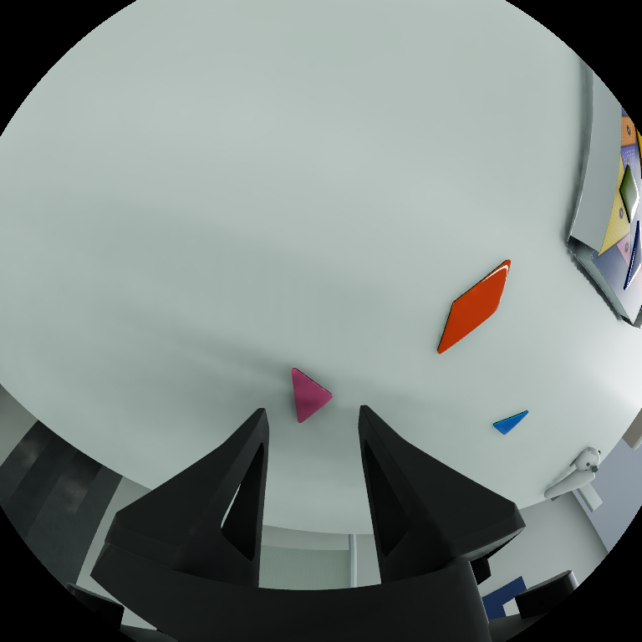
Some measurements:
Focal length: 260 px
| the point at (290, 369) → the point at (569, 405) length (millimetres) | 283 |
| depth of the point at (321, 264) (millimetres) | 105 |
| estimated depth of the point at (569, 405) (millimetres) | 164 |
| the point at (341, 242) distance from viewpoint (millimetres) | 102 |
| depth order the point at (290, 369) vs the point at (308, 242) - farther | point at (290, 369) |
